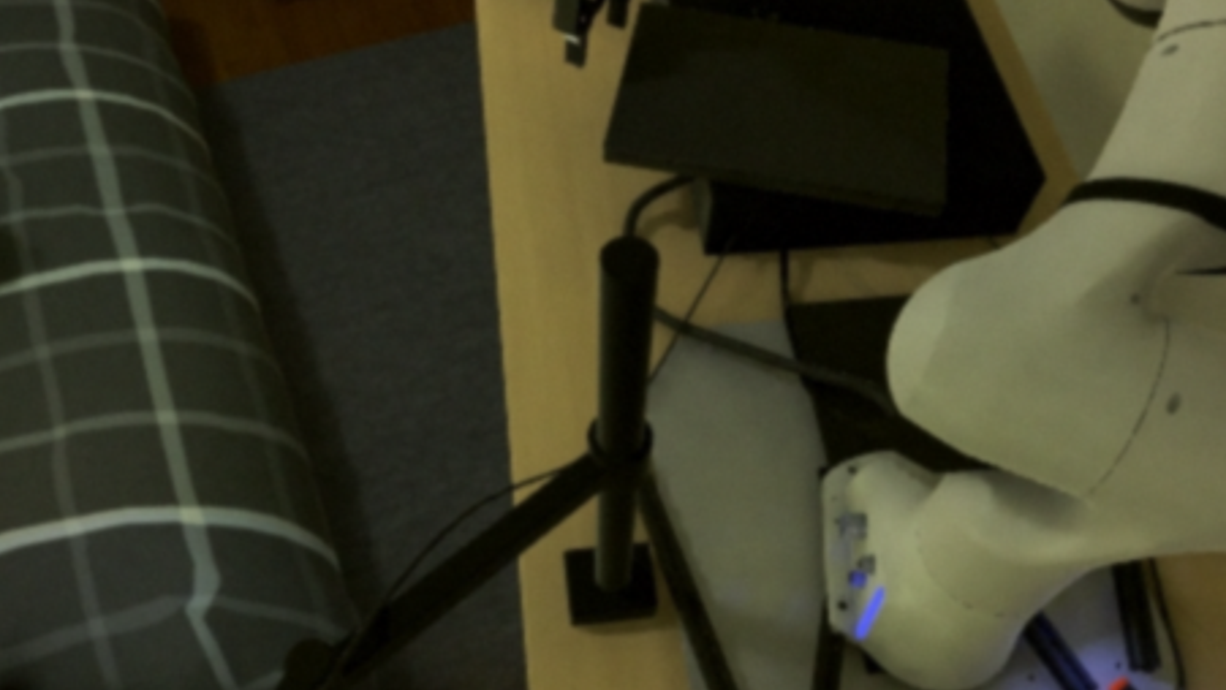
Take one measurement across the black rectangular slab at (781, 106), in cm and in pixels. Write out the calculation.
Real size ≈ 33.9 cm
Edge pixels: (619, 81), (945, 133)
Size in pixels = √((945 − 619)² + (133 − 81)²) = 330 px
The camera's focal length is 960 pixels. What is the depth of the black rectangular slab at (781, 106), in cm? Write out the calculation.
Distance from the camera = focal length × real size ÷ size in pixels = 960 × 33.9 ÷ 330 = 98.6 cm
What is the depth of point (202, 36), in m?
2.466
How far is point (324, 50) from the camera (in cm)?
246.7
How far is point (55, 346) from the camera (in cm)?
150.4
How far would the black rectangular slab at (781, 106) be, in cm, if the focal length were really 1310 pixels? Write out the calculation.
Distance from the camera = focal length × real size ÷ size in pixels = 1310 × 33.9 ÷ 330 = 134.6 cm
